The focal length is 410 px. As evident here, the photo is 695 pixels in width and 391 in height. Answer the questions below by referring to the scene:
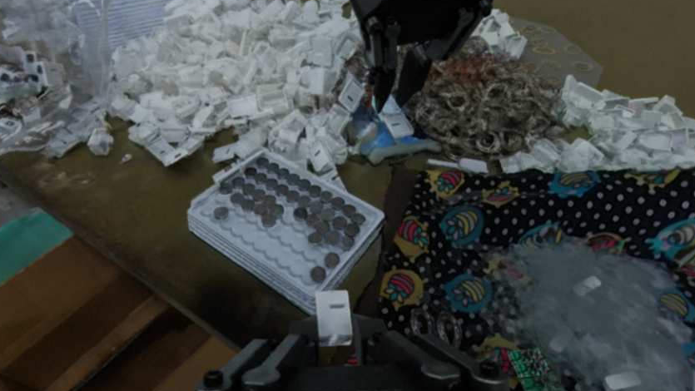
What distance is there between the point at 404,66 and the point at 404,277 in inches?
6.70

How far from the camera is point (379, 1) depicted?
0.250 metres

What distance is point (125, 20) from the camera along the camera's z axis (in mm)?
488

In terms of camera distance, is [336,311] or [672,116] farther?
[672,116]

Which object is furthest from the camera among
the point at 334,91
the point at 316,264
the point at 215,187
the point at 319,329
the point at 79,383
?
the point at 79,383

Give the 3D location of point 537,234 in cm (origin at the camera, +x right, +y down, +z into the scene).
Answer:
(14.7, 3.0, 32.8)

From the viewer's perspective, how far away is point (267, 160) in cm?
35.6

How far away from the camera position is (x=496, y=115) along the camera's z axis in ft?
1.313

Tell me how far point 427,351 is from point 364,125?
304 mm

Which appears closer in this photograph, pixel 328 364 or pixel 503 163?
pixel 328 364

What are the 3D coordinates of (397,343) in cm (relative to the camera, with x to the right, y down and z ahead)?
(1.7, 5.1, 14.0)

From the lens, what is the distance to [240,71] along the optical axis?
1.341ft

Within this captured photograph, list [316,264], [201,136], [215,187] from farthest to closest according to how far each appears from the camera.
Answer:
[201,136] → [215,187] → [316,264]

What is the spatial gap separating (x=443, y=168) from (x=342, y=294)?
198mm

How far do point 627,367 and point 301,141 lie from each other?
0.297 meters

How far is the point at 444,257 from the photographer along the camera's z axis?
32.3cm

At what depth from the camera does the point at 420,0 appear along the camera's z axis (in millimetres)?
257

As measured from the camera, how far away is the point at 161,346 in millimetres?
730

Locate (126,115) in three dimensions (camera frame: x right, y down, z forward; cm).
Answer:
(-23.3, -8.4, 41.5)

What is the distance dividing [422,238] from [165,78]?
1.021ft

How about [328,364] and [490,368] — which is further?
[328,364]

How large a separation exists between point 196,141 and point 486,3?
0.274m

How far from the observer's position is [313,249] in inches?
11.76
